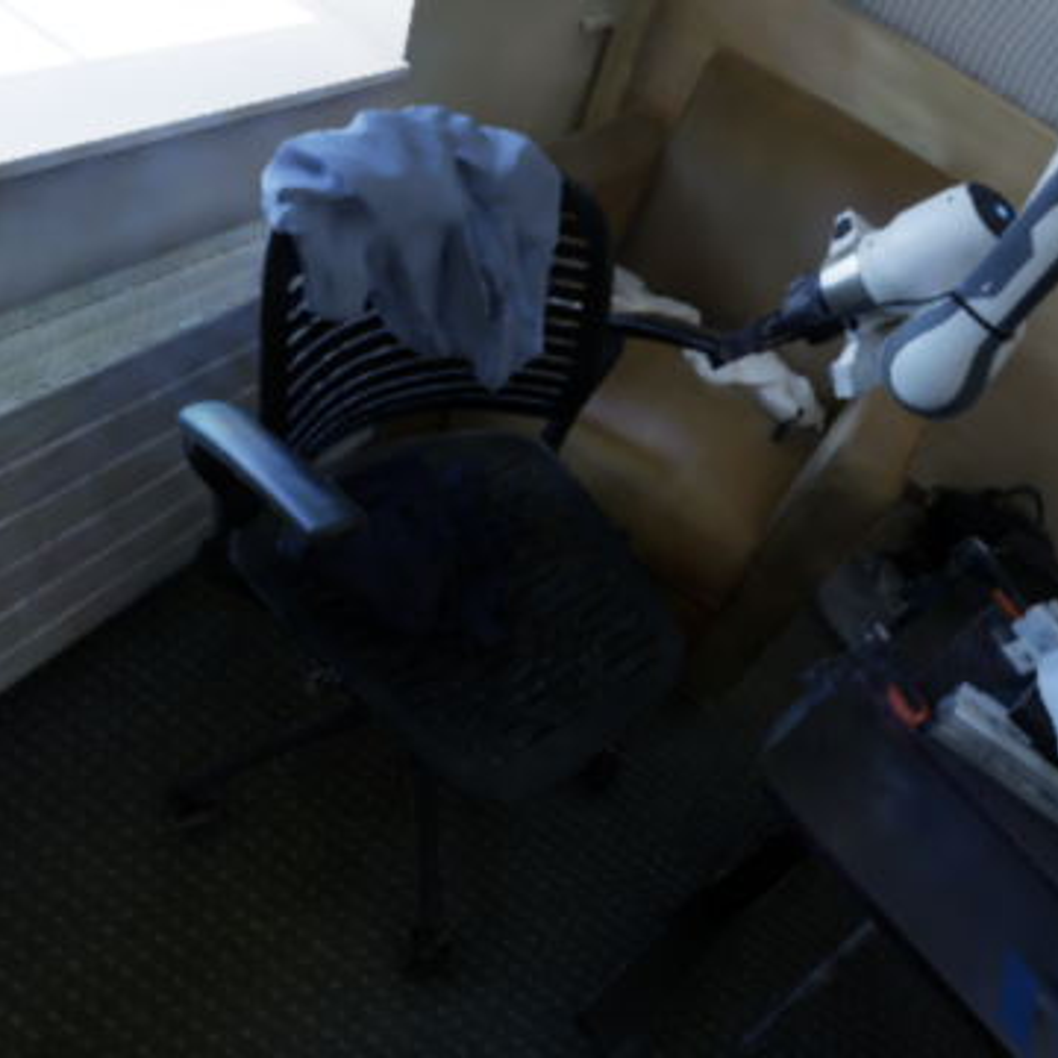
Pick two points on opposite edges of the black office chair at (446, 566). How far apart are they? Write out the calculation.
Physical size ≈ 55.4 cm
Edge pixels: (206, 538), (660, 592)
Apparent size = sqrt((660 - 206)^2 + (592 - 538)^2) = 457 px
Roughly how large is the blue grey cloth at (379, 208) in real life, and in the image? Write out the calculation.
Physical size ≈ 31.7 cm
Edge pixels: (270, 162), (546, 279)
Apparent size = sqrt((546 - 270)^2 + (279 - 162)^2) = 300 px
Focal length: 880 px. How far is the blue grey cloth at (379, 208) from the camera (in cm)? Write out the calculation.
Depth = focal length * physical size / apparent size = 880 * 31.7 / 300 = 93.0 cm
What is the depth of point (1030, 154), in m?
1.597
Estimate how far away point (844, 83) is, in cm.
166.0
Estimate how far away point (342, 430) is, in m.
1.036
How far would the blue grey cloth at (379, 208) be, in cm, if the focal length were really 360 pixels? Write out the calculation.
Depth = focal length * physical size / apparent size = 360 * 31.7 / 300 = 38.0 cm
